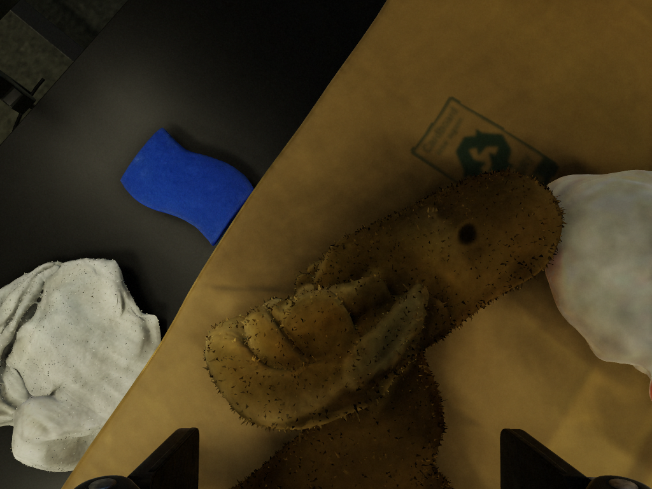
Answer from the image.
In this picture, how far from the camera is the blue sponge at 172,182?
42.6 cm
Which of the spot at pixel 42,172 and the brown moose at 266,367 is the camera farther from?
the spot at pixel 42,172
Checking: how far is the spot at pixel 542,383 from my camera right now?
17.6 cm
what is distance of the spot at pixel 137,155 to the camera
43.5 cm
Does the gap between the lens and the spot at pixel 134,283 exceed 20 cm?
yes
